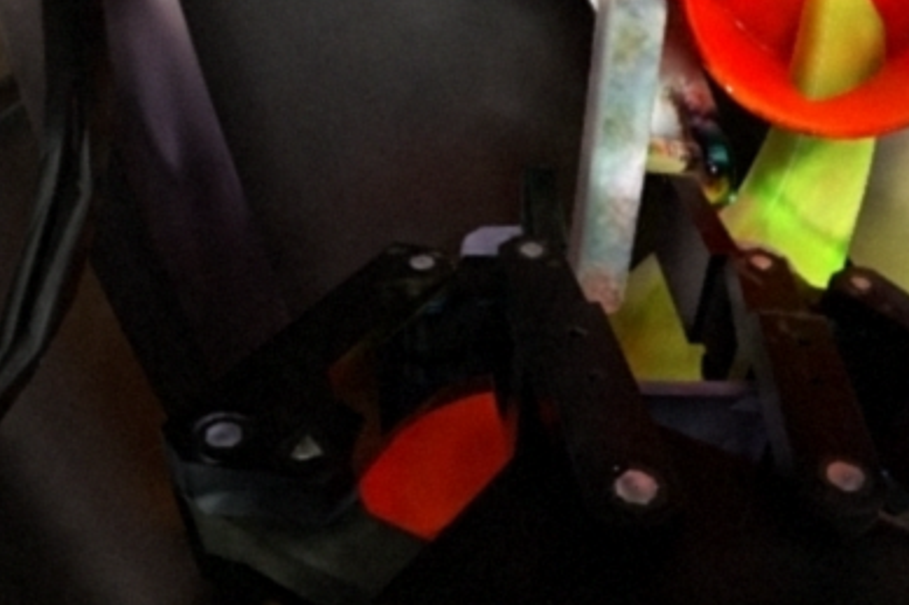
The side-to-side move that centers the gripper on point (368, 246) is 2.4 inches to the left.
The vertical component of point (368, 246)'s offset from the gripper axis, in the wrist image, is 1.0 inches down.
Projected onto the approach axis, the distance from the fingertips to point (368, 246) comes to 1.0 inches.
